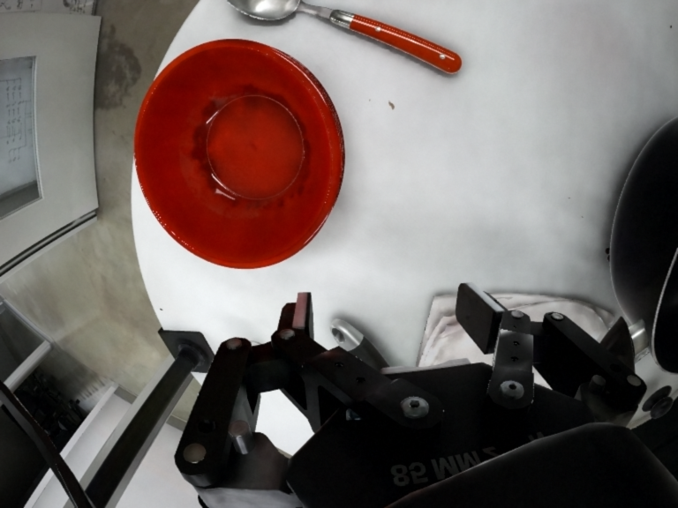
| point-to-point distance the red bowl near (269, 144)–the spoon near (451, 62) (inches) | 6.0 |
| the red bowl near (269, 144) range from camera (inches) | 9.2 |
| the spot at pixel (310, 372) or the spoon near (451, 62) farther away | spoon near (451, 62) |
| Euclidean distance the spot at pixel (598, 291) to the spot at pixel (478, 22) (inches) | 11.2 |
| the spot at pixel (478, 22) depth (inches) | 7.0 |
| Euclidean the spot at pixel (342, 17)–the spot at pixel (324, 236) (inches) | 7.4 |
| the spot at pixel (598, 291) depth (inches) | 10.1 |
